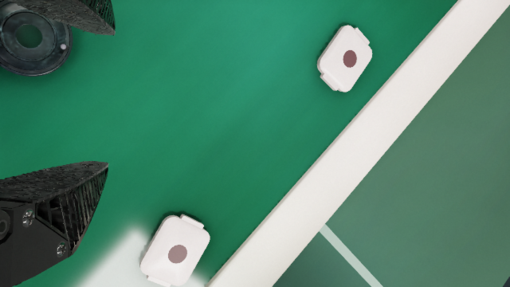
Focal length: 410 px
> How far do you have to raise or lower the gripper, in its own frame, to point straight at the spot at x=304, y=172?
Move 54 mm down.
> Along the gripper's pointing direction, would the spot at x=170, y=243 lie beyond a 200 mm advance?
No.
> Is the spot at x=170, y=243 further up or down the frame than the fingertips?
The spot at x=170, y=243 is further down in the frame.
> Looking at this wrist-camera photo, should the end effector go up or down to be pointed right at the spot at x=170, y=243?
Head down to aim at the spot at x=170, y=243.
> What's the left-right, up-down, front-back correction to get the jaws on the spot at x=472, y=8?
251 mm right, 90 mm up and 213 mm forward.
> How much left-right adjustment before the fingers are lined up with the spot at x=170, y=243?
From here, 5 mm right.
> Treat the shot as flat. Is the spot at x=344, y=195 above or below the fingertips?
In the shot, the spot at x=344, y=195 is below the fingertips.
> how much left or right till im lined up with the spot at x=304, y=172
98 mm right or so.
